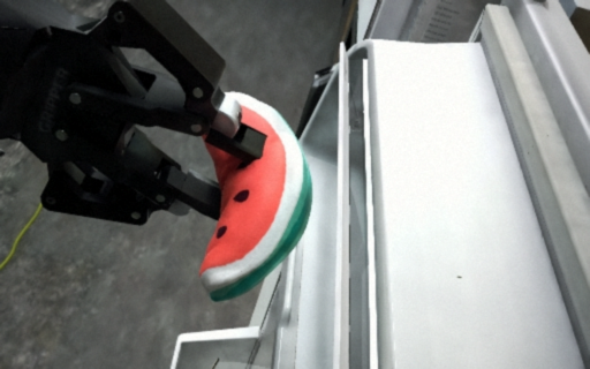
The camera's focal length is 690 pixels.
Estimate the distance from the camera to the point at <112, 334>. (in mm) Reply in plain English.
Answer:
Approximately 2217 mm.
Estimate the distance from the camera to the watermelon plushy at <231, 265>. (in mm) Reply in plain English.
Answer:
Approximately 311 mm.
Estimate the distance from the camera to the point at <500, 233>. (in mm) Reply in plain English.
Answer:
Approximately 352 mm.
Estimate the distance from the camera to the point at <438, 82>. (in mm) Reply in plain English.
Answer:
Approximately 471 mm.
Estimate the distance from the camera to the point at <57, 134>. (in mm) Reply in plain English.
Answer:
Approximately 340 mm.
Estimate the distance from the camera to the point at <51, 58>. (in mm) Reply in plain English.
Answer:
Approximately 323 mm.
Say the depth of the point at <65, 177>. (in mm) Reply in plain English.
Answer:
Approximately 366 mm.
